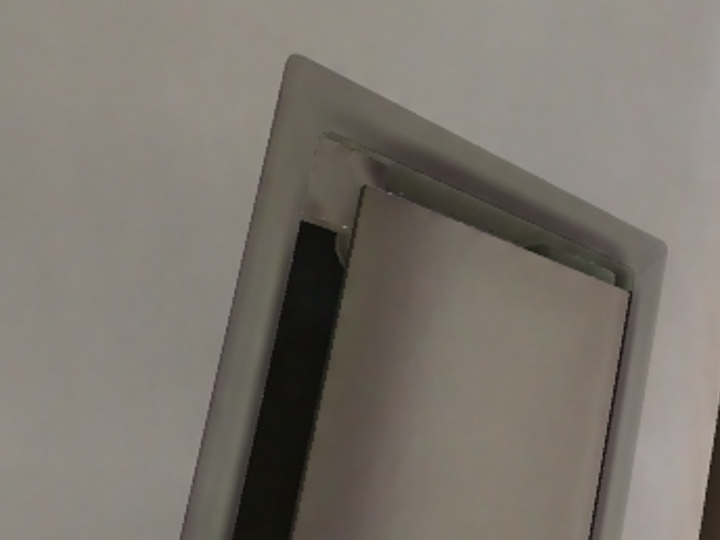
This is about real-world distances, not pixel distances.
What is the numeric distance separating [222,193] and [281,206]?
0.012 m

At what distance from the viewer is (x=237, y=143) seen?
0.495ft

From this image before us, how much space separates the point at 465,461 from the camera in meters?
0.167

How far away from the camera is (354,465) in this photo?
0.153m

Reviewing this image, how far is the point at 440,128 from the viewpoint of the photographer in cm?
17.2

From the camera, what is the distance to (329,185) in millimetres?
162

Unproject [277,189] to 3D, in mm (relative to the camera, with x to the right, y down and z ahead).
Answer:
(-14, -16, 152)

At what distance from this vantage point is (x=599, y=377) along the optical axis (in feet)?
0.628

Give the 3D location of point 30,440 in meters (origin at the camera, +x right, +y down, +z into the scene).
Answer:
(-0.057, 0.033, 0.129)

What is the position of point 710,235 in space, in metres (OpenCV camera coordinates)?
(0.136, -0.013, 0.224)

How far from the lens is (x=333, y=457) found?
0.496 feet

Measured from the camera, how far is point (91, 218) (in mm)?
137

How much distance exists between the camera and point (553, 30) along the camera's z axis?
0.195 m
